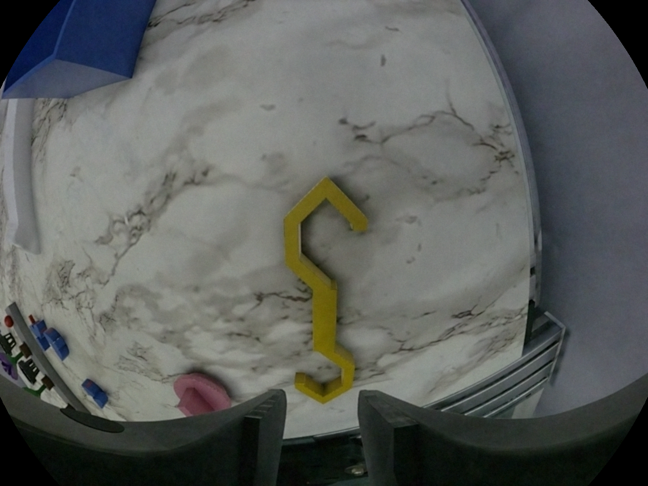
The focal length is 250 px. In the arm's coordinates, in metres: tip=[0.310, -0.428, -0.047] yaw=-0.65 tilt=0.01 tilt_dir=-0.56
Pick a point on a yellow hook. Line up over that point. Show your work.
Yellow hook: pixel (327, 306)
Going straight down, the gripper lands at: (323, 329)
Offset right in the image ≈ 0.002 m
Offset up in the image ≈ 0.014 m
Image right, in the arm's axes = (cos(yaw), sin(yaw)) = (cos(-0.65), sin(-0.65)) = (0.796, -0.605)
Image up, in the arm's axes = (-sin(yaw), cos(yaw)) = (0.605, 0.796)
Move = offset right * image right + offset up * image up = 0.002 * (0.796, -0.605) + 0.014 * (0.605, 0.796) = (0.010, 0.010) m
Goal = tip + move = (0.310, -0.428) + (0.010, 0.010) = (0.320, -0.418) m
Length of the move = sqrt(0.010^2 + 0.010^2) = 0.014 m
Lined up already (within 0.02 m)? 0.014 < 0.02, so yes
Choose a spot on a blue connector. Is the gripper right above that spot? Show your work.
Blue connector: pixel (99, 398)
Going straight down, the gripper lands at: (323, 329)
Offset right in the image ≈ -0.235 m
Offset up in the image ≈ -0.126 m
Image right, in the arm's axes = (cos(yaw), sin(yaw)) = (cos(-0.65), sin(-0.65)) = (0.796, -0.605)
Image up, in the arm's axes = (-sin(yaw), cos(yaw)) = (0.605, 0.796)
Move = offset right * image right + offset up * image up = -0.235 * (0.796, -0.605) + (-0.126) * (0.605, 0.796) = (-0.263, 0.042) m
Goal = tip + move = (0.310, -0.428) + (-0.263, 0.042) = (0.047, -0.386) m
Length of the move = sqrt((-0.263)^2 + 0.042^2) = 0.266 m
Lined up (within 0.02 m)? 0.266 >= 0.02, so no
